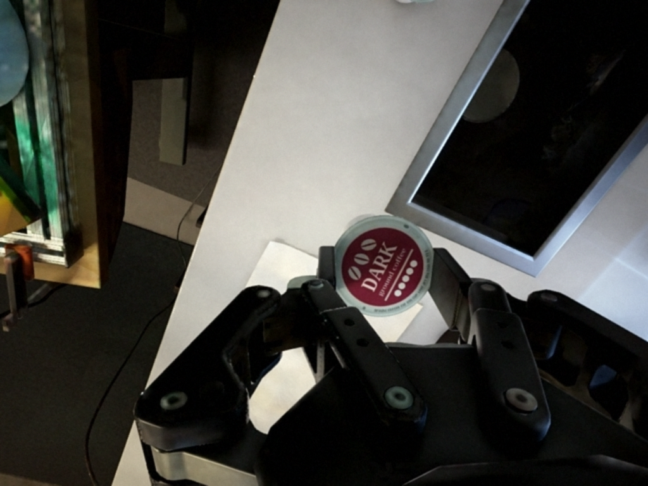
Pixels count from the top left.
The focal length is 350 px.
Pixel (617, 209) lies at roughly 14 inches from the camera.
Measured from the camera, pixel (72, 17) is 15 inches away.
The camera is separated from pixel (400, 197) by 13 inches.
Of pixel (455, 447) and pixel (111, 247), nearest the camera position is pixel (455, 447).
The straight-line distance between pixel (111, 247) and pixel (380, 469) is 24 inches.
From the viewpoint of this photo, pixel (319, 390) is 3 inches away.
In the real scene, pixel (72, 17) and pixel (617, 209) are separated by 23 inches, point to point.
